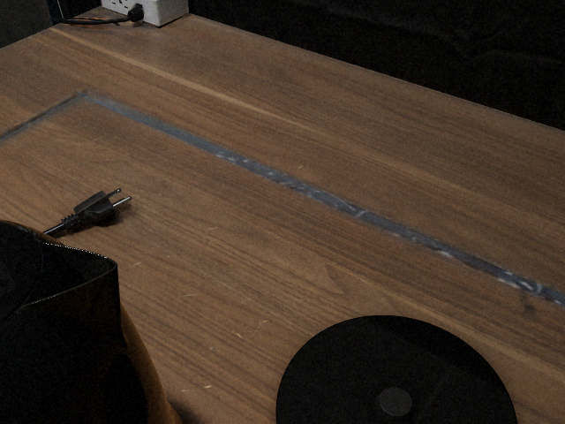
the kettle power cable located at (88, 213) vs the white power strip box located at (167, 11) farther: white power strip box
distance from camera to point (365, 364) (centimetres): 47.8
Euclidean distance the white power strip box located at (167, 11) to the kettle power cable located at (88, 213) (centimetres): 47.9
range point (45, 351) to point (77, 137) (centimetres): 51.6
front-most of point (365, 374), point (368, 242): point (365, 374)
